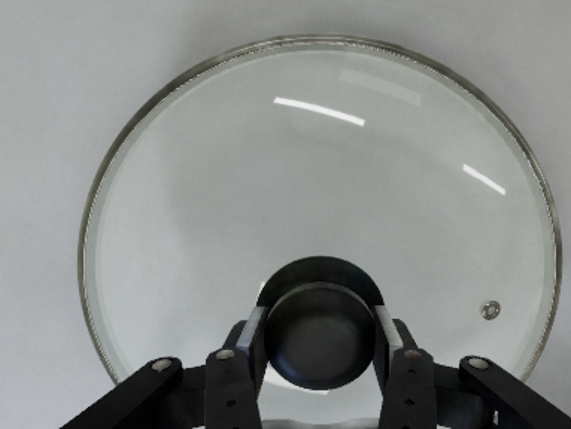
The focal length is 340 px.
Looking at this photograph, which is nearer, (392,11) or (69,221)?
(392,11)

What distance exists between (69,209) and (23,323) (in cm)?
9.0

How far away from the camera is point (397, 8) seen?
0.639 ft

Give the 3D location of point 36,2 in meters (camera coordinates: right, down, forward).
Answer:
(-0.135, -0.116, 0.215)

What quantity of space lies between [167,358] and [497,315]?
14.7cm

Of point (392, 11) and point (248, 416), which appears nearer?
point (248, 416)

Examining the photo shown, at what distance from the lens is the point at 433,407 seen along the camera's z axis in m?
0.074

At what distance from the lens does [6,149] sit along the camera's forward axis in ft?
0.755

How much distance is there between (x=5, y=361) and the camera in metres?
0.254

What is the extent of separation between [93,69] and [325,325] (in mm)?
198

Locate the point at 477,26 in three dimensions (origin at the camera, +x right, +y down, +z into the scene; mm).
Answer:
(109, -105, 191)

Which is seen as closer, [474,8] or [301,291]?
[301,291]

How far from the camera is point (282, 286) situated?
0.149 metres

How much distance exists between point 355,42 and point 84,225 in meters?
0.153

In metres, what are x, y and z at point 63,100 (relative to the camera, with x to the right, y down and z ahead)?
(-0.128, -0.065, 0.222)

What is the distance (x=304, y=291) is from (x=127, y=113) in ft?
0.524

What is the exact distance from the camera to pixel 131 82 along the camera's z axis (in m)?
0.216

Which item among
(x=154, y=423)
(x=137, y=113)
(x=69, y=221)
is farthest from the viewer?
(x=69, y=221)

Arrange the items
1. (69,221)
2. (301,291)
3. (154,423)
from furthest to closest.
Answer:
(69,221), (301,291), (154,423)

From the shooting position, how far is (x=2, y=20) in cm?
21.9

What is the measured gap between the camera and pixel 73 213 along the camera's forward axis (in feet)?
0.762

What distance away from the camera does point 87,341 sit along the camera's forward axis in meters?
0.246

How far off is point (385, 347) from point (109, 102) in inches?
8.09
